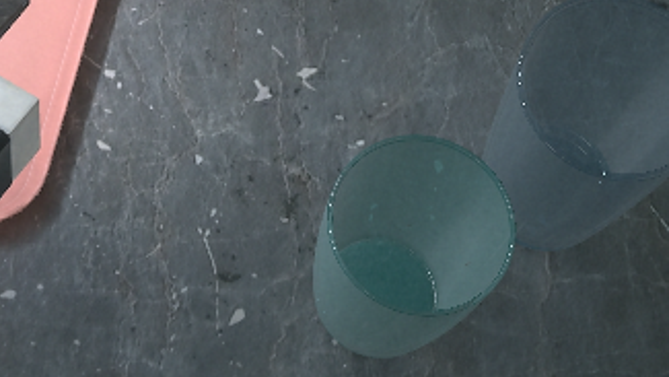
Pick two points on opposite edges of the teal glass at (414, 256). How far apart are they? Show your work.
Actual span ~ 8.1 cm
Edge pixels: (337, 179), (471, 313)
Span in the image = sqrt((471 - 337)**2 + (313 - 179)**2) = 190 px
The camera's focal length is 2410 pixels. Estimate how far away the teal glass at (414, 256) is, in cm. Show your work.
Depth = focal length * actual span / span in the image = 2410 * 8.1 / 190 = 102.7 cm
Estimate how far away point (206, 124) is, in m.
1.150
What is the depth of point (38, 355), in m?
1.104
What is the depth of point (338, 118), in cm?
115.3
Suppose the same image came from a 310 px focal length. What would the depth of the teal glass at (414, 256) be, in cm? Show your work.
Depth = focal length * actual span / span in the image = 310 * 8.1 / 190 = 13.2 cm
